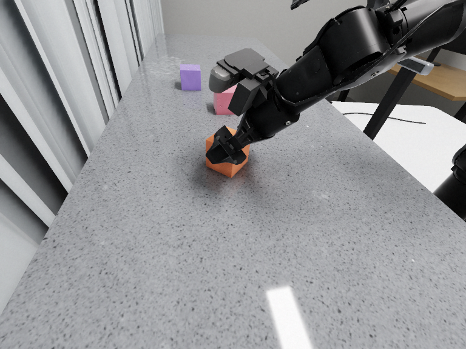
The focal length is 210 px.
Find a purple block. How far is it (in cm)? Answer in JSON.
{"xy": [190, 79], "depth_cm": 66.4}
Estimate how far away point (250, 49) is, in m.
0.304
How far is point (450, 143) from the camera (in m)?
0.783
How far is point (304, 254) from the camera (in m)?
0.290
